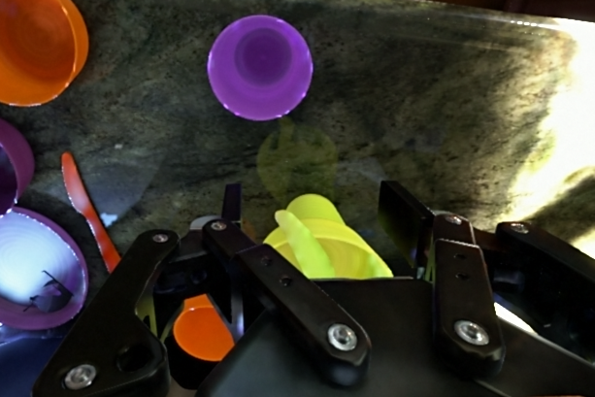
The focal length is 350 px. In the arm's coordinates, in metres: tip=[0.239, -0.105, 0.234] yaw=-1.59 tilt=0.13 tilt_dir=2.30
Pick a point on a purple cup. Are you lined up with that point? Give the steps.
Purple cup: at (272, 78)
Where the gripper would land: (290, 101)
Gap right in the image: about -0.018 m
Gap up in the image: about 0.024 m
Image right, in the arm's axes = (cos(yaw), sin(yaw)) = (cos(-1.59), sin(-1.59)) = (-0.019, -1.000)
Image up, in the arm's axes = (-sin(yaw), cos(yaw)) = (1.000, -0.019)
Move = gap right * image right + gap up * image up = -0.018 * (-0.019, -1.000) + 0.024 * (1.000, -0.019) = (0.024, 0.018) m
New position = tip + move = (0.239, -0.105) + (0.024, 0.018) = (0.263, -0.087) m
Distance to move = sqrt(0.024^2 + 0.018^2) = 0.030 m
Lined up (within 0.02 m)? 0.030 >= 0.02, so no
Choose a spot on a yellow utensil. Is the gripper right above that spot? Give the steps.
Yellow utensil: at (321, 268)
Where the gripper would land: (290, 101)
Gap right in the image: about 0.020 m
Gap up in the image: about -0.091 m
Image right, in the arm's axes = (cos(yaw), sin(yaw)) = (cos(-1.59), sin(-1.59)) = (-0.019, -1.000)
Image up, in the arm's axes = (-sin(yaw), cos(yaw)) = (1.000, -0.019)
Move = gap right * image right + gap up * image up = 0.020 * (-0.019, -1.000) + (-0.091) * (1.000, -0.019) = (-0.091, -0.018) m
New position = tip + move = (0.239, -0.105) + (-0.091, -0.018) = (0.148, -0.123) m
Distance to move = sqrt((-0.091)^2 + (-0.018)^2) = 0.093 m
Lined up (within 0.02 m)? 0.093 >= 0.02, so no
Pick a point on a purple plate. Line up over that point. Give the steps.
Purple plate: at (23, 239)
Where the gripper would land: (290, 101)
Gap right in the image: about -0.323 m
Gap up in the image: about -0.176 m
Image right, in the arm's axes = (cos(yaw), sin(yaw)) = (cos(-1.59), sin(-1.59)) = (-0.019, -1.000)
Image up, in the arm's axes = (-sin(yaw), cos(yaw)) = (1.000, -0.019)
Move = gap right * image right + gap up * image up = -0.323 * (-0.019, -1.000) + (-0.176) * (1.000, -0.019) = (-0.170, 0.326) m
New position = tip + move = (0.239, -0.105) + (-0.170, 0.326) = (0.069, 0.221) m
Distance to move = sqrt((-0.170)^2 + 0.326^2) = 0.368 m
Lined up before moving (within 0.02 m)? 0.368 >= 0.02, so no
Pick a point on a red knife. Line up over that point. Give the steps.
Red knife: at (80, 191)
Where the gripper would land: (290, 101)
Gap right in the image: about -0.236 m
Gap up in the image: about -0.107 m
Image right, in the arm's axes = (cos(yaw), sin(yaw)) = (cos(-1.59), sin(-1.59)) = (-0.019, -1.000)
Image up, in the arm's axes = (-sin(yaw), cos(yaw)) = (1.000, -0.019)
Move = gap right * image right + gap up * image up = -0.236 * (-0.019, -1.000) + (-0.107) * (1.000, -0.019) = (-0.103, 0.238) m
New position = tip + move = (0.239, -0.105) + (-0.103, 0.238) = (0.136, 0.133) m
Distance to move = sqrt((-0.103)^2 + 0.238^2) = 0.259 m
Lined up before moving (within 0.02 m)? 0.259 >= 0.02, so no
